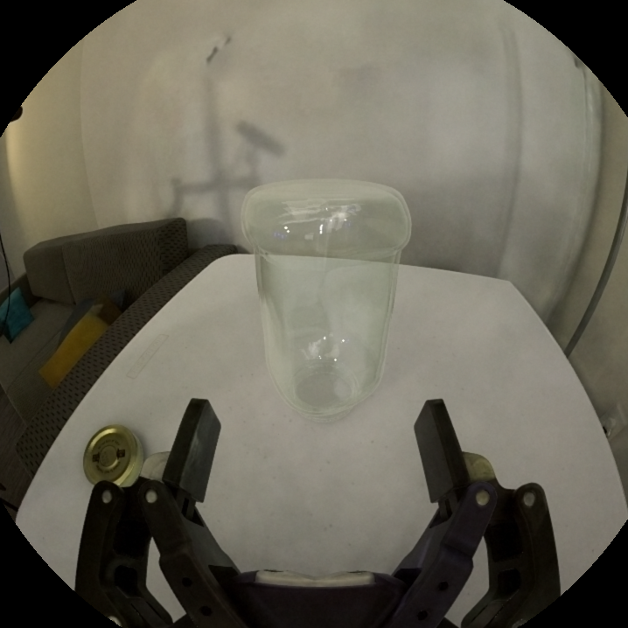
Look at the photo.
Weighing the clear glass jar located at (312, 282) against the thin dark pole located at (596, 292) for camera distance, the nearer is the clear glass jar.
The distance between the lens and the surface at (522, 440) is 6.0in.
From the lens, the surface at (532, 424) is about 6.4in away.
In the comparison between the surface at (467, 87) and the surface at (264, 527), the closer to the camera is the surface at (264, 527).
